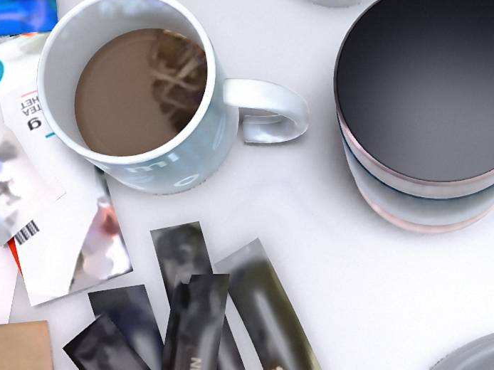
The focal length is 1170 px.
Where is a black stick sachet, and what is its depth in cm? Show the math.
Position in the image: (268, 305)
Edge pixels: (244, 325), (291, 303)
Size in pixels = sqrt((291 - 244)^2 + (325 - 303)^2) = 52 px
Physical size ≈ 2.5 cm
Depth = focal length * physical size / size in pixels = 1170 * 2.5 / 52 = 56.2 cm
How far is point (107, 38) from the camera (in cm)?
57.0
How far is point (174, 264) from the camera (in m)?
0.580
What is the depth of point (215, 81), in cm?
51.2
